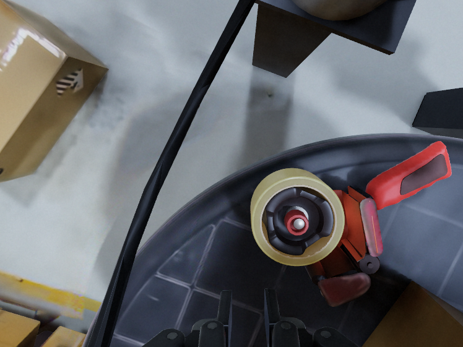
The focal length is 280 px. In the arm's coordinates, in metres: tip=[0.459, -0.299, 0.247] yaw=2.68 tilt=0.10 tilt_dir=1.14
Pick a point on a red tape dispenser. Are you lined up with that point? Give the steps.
Red tape dispenser: at (337, 292)
Spot straight below the gripper: (246, 213)
Gap right in the picture ≈ 0.096 m
Gap up in the picture ≈ -0.064 m
Picture right, in the arm's axes = (cos(yaw), sin(yaw)) = (cos(2.68), sin(2.68)) = (-0.895, 0.445)
Picture up, in the arm's axes = (-sin(yaw), cos(yaw)) = (-0.445, -0.895)
Move = gap right × picture right + gap up × picture up = 0.096 × (-0.895, 0.445) + (-0.064) × (-0.445, -0.895) = (-0.057, 0.100) m
Target = tip + move = (0.459, -0.299) + (-0.057, 0.100) = (0.402, -0.199) m
Length of the move = √((-0.057)² + 0.100²) = 0.115 m
Lined up (within 0.02 m)? 0.115 ≥ 0.02, so no
